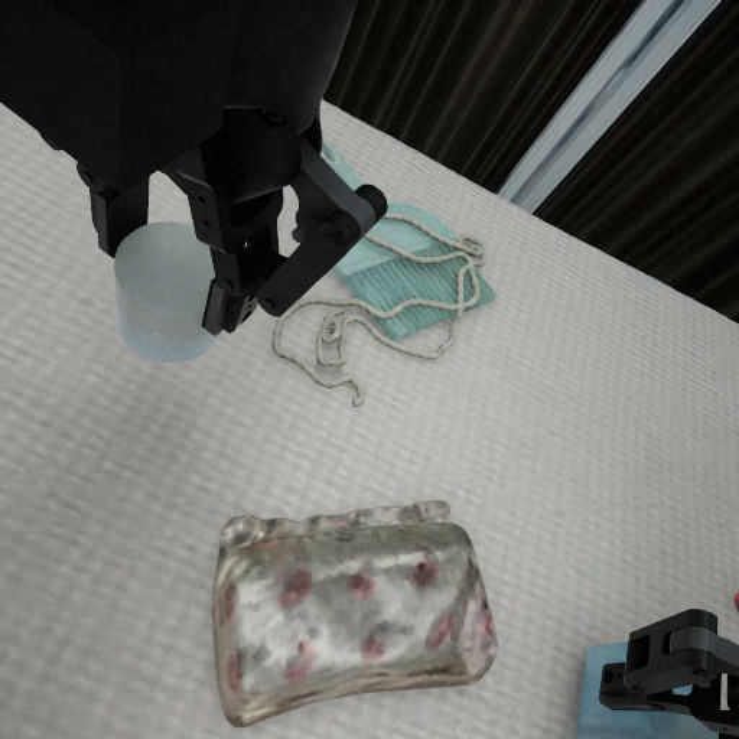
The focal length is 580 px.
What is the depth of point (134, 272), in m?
0.244
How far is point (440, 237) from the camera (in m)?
0.465
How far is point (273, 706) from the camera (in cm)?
28.3
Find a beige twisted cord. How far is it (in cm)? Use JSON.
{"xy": [475, 250], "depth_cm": 48.4}
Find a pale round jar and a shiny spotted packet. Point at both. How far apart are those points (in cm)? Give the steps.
Pale round jar: at (142, 339), depth: about 26.1 cm
Shiny spotted packet: at (363, 592), depth: about 29.8 cm
Gap across the image: about 16.1 cm
Depth gap = 29.8 - 26.1 = 3.7 cm
Straight-line distance = sqrt(gap across the image^2 + depth gap^2) = sqrt(16.1^2 + 3.7^2) = 16.5 cm
